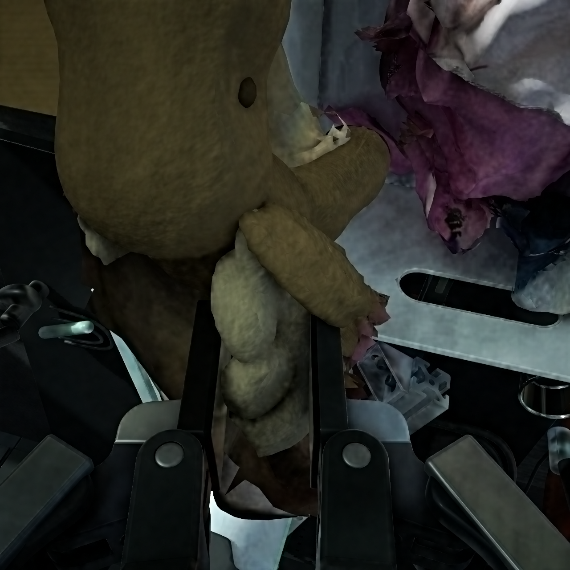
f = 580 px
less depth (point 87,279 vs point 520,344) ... point 87,279
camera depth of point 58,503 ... 4 in
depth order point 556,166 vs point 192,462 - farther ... point 556,166
